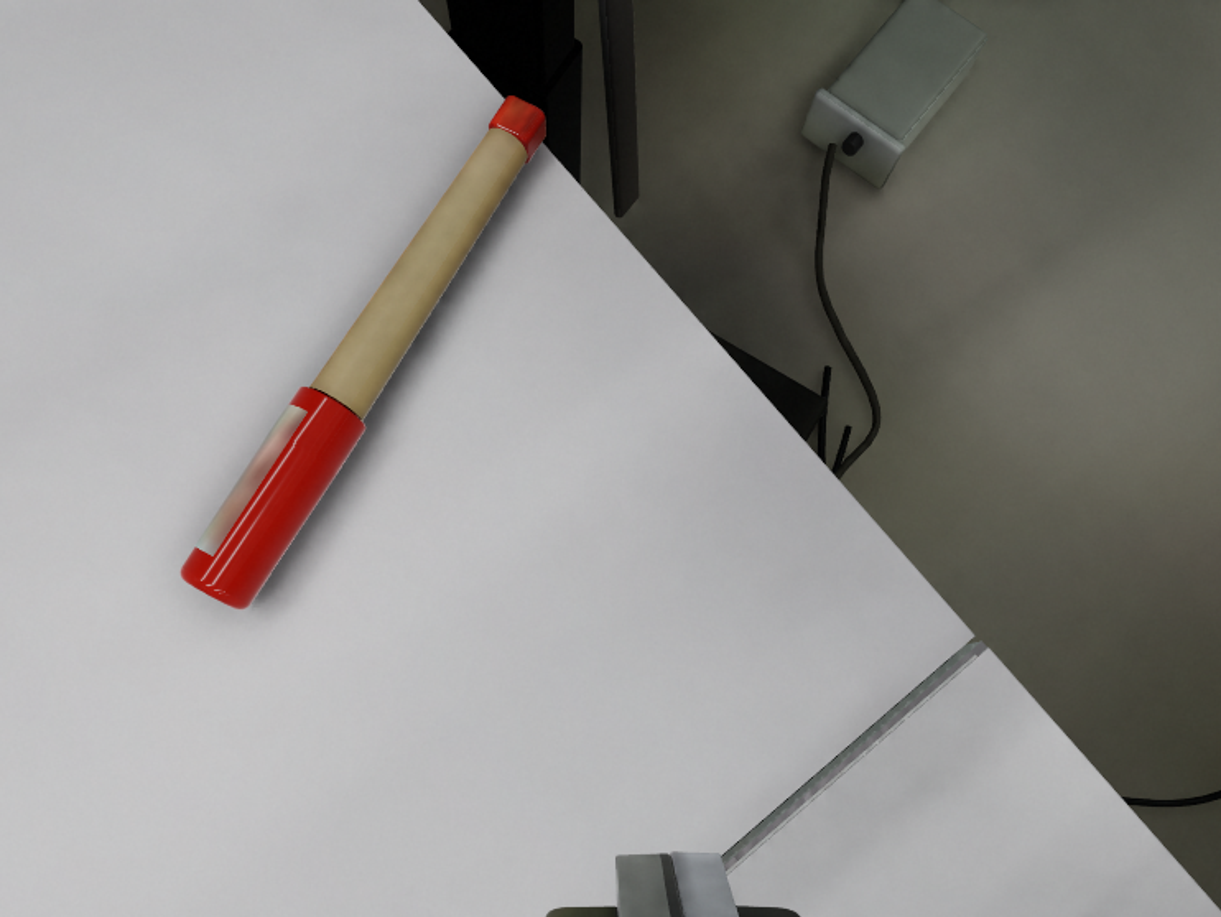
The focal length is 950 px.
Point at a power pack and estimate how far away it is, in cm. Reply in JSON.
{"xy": [848, 112], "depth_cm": 98.4}
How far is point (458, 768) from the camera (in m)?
0.197
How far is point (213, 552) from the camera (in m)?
0.187
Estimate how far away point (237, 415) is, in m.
0.211
